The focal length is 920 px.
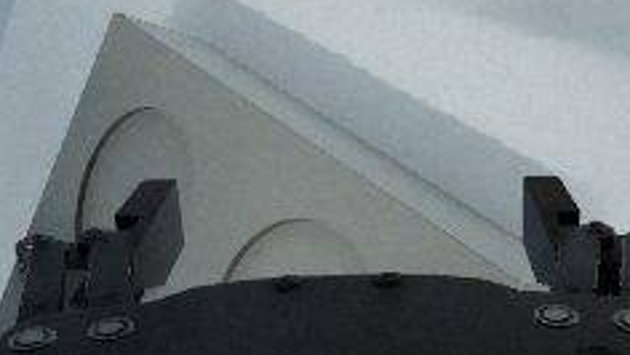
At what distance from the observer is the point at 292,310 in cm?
12.8

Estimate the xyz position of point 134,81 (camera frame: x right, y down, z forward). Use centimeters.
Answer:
(-7.3, -3.9, 37.9)

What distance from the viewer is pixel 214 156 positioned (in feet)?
1.093

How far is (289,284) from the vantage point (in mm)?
134

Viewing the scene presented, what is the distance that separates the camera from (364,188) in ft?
0.912

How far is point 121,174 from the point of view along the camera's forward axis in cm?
38.0

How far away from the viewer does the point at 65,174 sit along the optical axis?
406mm

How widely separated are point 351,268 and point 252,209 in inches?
1.94

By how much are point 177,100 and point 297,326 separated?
242 millimetres

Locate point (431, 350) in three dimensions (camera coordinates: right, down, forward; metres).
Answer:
(0.015, 0.022, 0.116)

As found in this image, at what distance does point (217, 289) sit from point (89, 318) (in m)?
0.018

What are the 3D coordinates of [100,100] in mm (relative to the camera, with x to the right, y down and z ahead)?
(-91, -33, 396)

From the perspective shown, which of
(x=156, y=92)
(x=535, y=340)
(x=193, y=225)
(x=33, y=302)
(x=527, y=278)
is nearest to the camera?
(x=535, y=340)

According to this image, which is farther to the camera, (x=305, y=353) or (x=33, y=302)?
(x=33, y=302)

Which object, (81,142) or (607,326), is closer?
(607,326)

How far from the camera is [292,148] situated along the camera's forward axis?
11.97 inches

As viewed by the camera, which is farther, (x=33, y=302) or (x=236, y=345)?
(x=33, y=302)

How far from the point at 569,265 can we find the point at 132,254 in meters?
0.073

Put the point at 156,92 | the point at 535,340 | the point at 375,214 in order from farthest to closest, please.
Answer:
1. the point at 156,92
2. the point at 375,214
3. the point at 535,340

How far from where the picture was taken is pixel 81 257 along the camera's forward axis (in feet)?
0.547

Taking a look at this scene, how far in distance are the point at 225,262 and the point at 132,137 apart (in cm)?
8.7

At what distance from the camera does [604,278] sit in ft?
0.492

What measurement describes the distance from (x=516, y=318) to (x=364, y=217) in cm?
15.5
